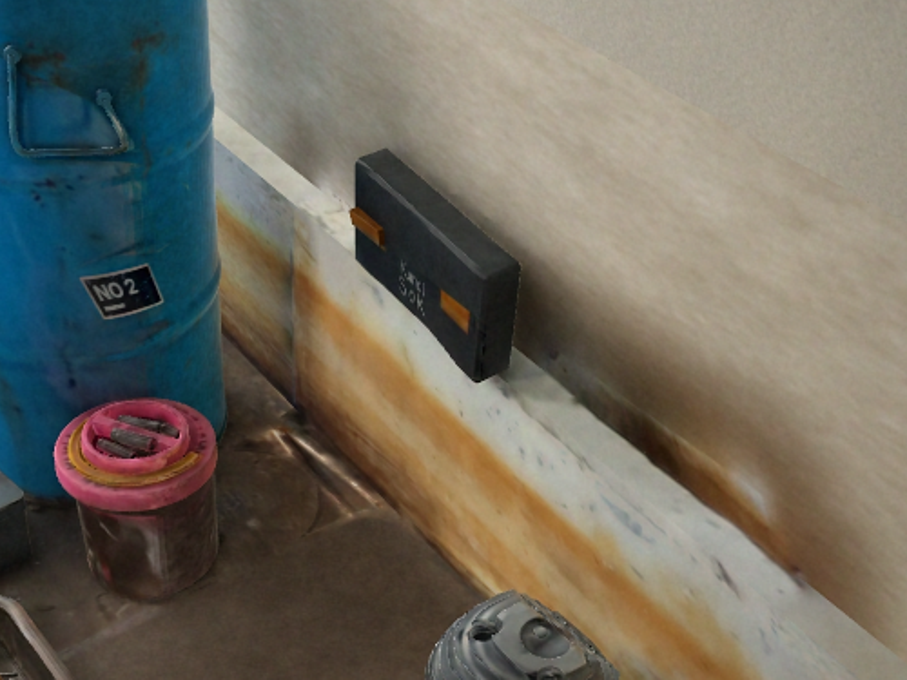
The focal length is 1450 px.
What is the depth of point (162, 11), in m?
1.228
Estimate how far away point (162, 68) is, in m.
1.253
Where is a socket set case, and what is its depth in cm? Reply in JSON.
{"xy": [421, 265], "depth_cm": 123.7}
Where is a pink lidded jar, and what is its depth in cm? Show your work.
Position in the image: (185, 555)
Edges: (87, 555), (217, 528)
Apparent span = √((217 - 87)² + (555 - 528)²) = 133 px
Real span ≈ 12.2 cm
Distance from the camera = focal length × real span / apparent span = 1450 × 12.2 / 133 = 133.0 cm
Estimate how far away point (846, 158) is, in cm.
88.2
